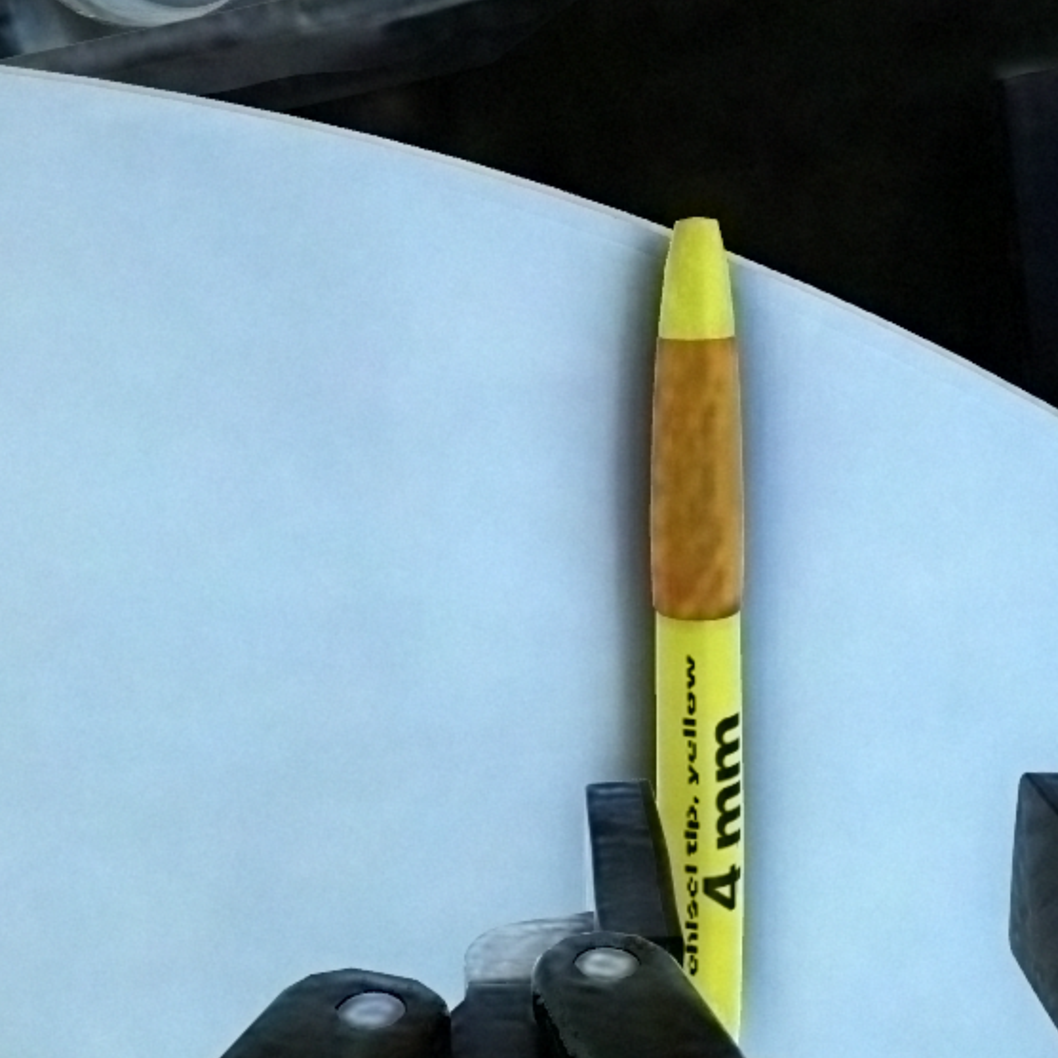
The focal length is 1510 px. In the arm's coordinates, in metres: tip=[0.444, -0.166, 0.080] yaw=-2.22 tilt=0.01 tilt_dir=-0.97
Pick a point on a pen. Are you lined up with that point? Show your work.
Pen: at (695, 773)
Spot straight below the gripper: (758, 709)
Offset right in the picture ≈ -0.011 m
Offset up in the picture ≈ -0.004 m
Picture right, in the arm's axes = (cos(yaw), sin(yaw)) = (cos(-2.22), sin(-2.22)) = (-0.605, -0.797)
Picture up, in the arm's axes = (-sin(yaw), cos(yaw)) = (0.797, -0.605)
Move = offset right × picture right + offset up × picture up = -0.011 × (-0.605, -0.797) + (-0.004) × (0.797, -0.605) = (0.003, 0.011) m
New position = tip + move = (0.444, -0.166) + (0.003, 0.011) = (0.447, -0.155) m
Distance to move = √(0.003² + 0.011²) = 0.011 m
Lined up (within 0.02 m)? 0.011 < 0.02, so yes
